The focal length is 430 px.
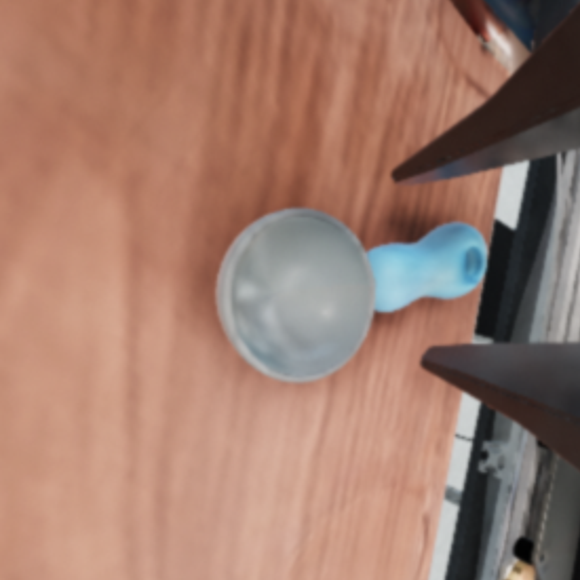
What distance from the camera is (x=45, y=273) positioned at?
0.317 ft

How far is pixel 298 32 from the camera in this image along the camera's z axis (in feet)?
0.390

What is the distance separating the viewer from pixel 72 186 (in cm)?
9.9

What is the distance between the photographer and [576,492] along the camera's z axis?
0.653 feet

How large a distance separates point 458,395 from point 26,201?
0.400ft

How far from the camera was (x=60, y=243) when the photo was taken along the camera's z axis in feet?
0.321

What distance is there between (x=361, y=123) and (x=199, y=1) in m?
0.041

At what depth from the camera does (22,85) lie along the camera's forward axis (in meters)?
0.097

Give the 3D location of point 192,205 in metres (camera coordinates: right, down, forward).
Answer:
(-0.015, -0.015, 0.107)

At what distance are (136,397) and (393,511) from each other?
0.084m

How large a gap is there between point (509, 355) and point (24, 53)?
4.18 inches

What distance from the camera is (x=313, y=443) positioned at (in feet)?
0.383

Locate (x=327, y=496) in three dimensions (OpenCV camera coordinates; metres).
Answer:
(0.013, 0.060, 0.118)

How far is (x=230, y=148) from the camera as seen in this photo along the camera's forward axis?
11.1 cm

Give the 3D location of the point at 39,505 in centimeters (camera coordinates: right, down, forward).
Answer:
(-4.1, 4.2, 9.4)

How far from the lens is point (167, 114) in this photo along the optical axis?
0.106 metres
